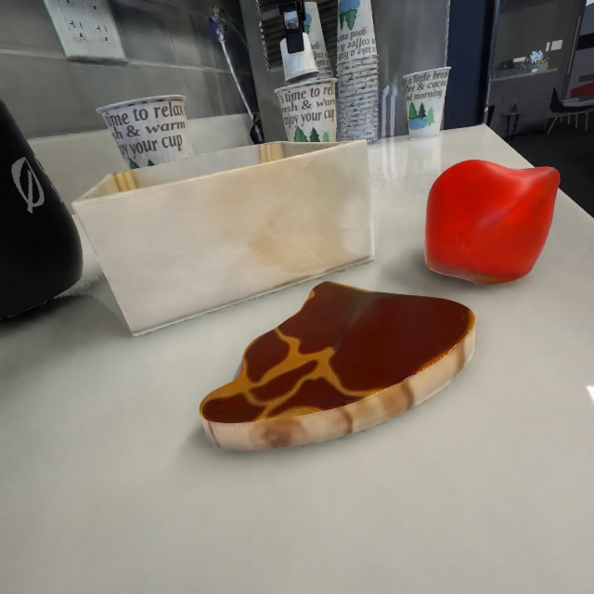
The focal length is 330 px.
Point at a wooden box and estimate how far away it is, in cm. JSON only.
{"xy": [276, 225], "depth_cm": 15.9}
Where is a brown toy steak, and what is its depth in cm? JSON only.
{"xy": [281, 395], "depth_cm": 9.1}
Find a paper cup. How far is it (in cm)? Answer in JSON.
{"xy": [433, 83], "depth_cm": 62.8}
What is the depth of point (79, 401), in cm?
12.1
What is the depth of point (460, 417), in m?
0.091
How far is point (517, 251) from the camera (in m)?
0.134
